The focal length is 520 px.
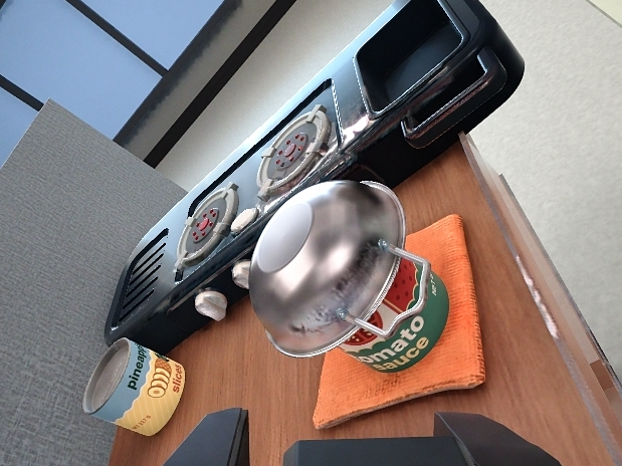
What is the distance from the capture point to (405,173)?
36.4cm

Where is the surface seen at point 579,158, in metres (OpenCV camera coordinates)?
(0.583, -0.163, 1.132)

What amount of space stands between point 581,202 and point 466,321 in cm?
94.9

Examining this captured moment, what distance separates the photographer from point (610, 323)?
0.90 m

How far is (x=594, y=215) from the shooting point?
103.2 centimetres

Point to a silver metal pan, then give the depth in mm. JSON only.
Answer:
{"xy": [297, 294], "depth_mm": 224}

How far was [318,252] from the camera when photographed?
224 mm

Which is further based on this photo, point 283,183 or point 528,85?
point 528,85

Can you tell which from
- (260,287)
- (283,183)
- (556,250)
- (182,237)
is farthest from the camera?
(556,250)

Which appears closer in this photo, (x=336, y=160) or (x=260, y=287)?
(x=260, y=287)

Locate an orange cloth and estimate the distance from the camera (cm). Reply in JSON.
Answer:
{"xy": [336, 399], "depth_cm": 29.3}

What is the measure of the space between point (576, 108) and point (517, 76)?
1.02m

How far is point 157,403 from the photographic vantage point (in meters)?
0.42

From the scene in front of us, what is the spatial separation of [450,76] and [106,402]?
1.124 feet

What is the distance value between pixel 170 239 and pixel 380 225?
0.34 metres

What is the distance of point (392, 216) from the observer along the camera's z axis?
0.773 ft

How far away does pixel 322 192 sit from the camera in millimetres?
246

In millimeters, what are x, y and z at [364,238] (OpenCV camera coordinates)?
(23, 2, 223)

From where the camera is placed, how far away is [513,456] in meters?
0.11
